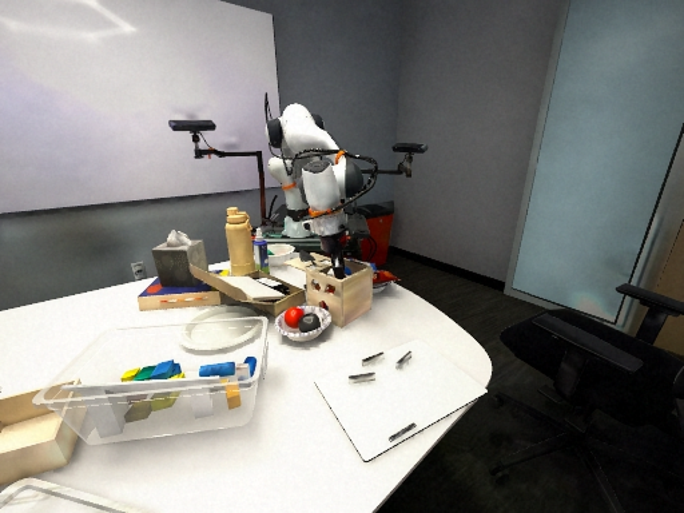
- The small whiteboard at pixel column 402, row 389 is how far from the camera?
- 619 mm
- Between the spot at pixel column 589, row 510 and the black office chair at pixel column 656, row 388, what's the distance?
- 548 mm
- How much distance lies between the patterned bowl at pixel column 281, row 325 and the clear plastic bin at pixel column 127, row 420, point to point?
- 375 mm
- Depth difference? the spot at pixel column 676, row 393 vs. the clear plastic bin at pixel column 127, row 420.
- 308 mm
